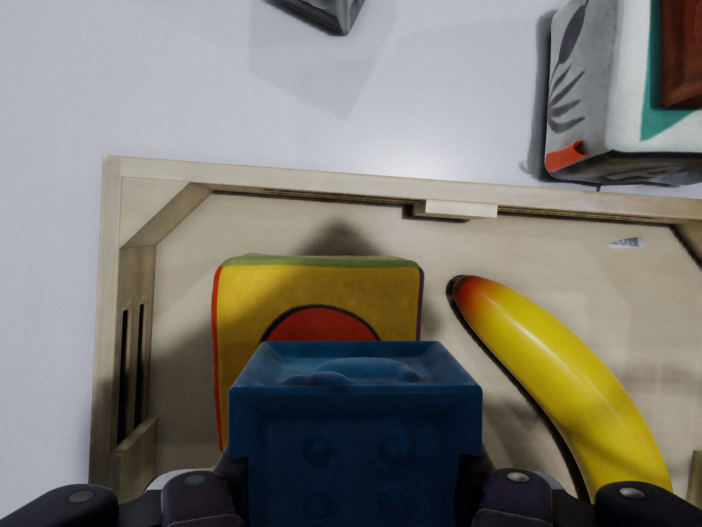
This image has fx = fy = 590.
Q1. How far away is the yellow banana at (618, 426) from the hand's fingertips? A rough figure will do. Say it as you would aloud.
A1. sixteen centimetres

